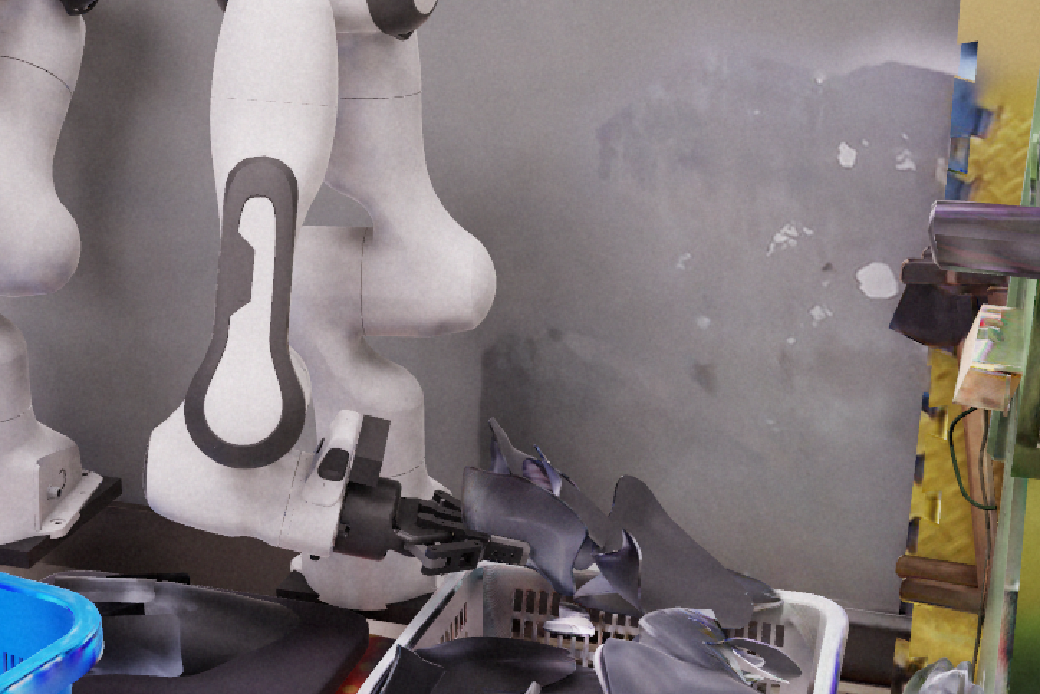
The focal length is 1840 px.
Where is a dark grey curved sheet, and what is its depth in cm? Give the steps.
Pixel: (507, 493)
Opposite edges: (462, 478), (752, 601)
Apparent size = sqrt((752 - 462)^2 + (601 - 478)^2) = 315 px
Physical size: about 30.5 cm
Depth = focal length * physical size / apparent size = 1840 * 30.5 / 315 = 178.2 cm
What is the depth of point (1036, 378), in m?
1.604
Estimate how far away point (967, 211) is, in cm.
158.0
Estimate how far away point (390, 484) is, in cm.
165.3
